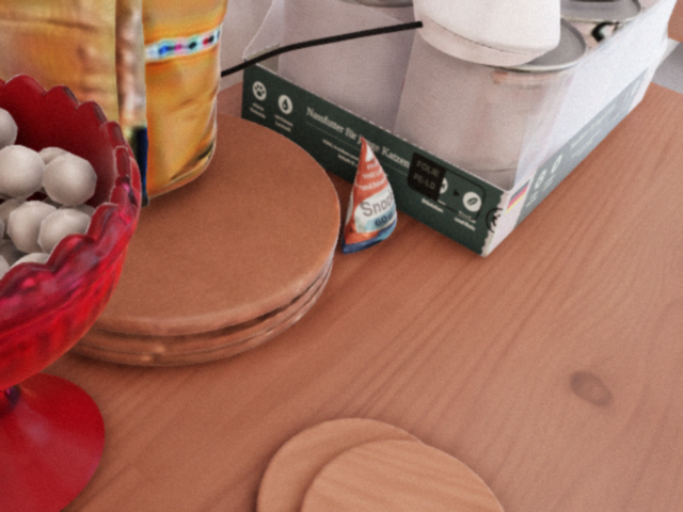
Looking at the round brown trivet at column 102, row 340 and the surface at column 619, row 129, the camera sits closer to the round brown trivet at column 102, row 340.
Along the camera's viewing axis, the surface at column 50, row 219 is 0.200 m out.
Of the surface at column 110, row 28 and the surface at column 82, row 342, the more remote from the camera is the surface at column 82, row 342.
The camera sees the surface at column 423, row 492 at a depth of 0.290 m.
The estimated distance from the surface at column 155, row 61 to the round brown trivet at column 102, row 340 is 0.129 m.
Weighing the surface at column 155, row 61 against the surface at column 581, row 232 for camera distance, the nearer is the surface at column 155, row 61.
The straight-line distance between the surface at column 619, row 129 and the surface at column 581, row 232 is 0.164 m.
